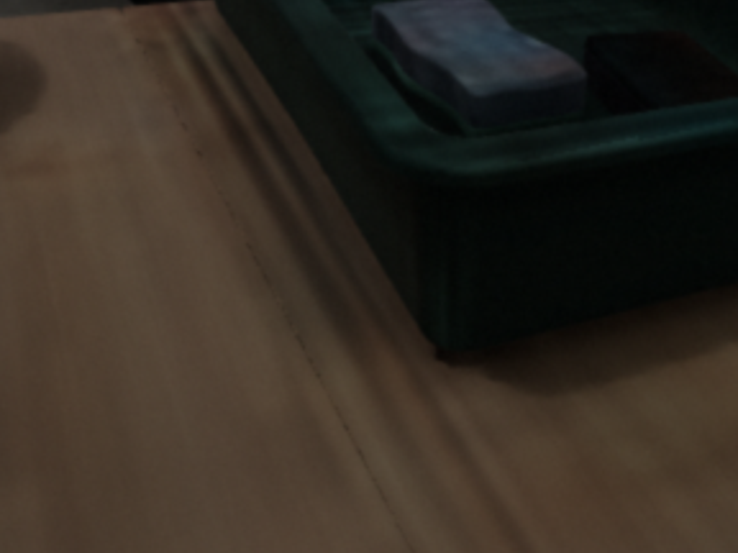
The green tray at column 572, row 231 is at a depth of 260 mm.
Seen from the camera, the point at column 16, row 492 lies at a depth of 250 mm.
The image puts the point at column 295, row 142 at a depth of 396 mm.
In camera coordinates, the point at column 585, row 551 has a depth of 226 mm.
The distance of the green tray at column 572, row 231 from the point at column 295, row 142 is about 167 mm.
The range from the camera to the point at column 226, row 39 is 484 mm.
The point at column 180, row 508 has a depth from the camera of 244 mm.
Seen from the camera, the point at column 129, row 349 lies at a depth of 292 mm.
